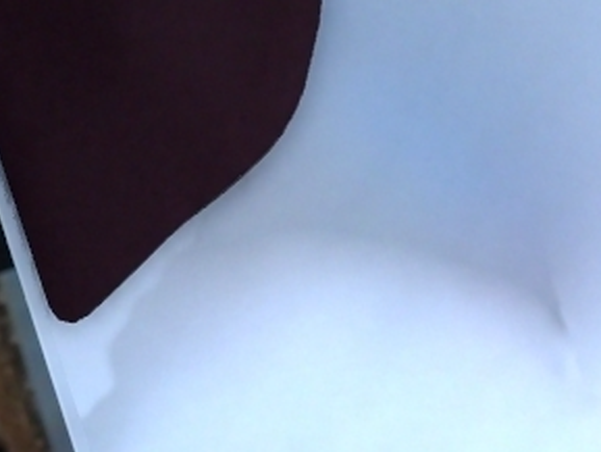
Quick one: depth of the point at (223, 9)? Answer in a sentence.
In camera coordinates, the point at (223, 9) has a depth of 640 millimeters.

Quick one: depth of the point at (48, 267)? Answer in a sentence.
In camera coordinates, the point at (48, 267) has a depth of 640 millimeters.

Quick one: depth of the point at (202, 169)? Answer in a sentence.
In camera coordinates, the point at (202, 169) has a depth of 636 millimeters.

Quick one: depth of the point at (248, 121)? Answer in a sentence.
In camera coordinates, the point at (248, 121) has a depth of 637 millimeters.

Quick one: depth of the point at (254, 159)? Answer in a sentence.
In camera coordinates, the point at (254, 159) has a depth of 640 millimeters.

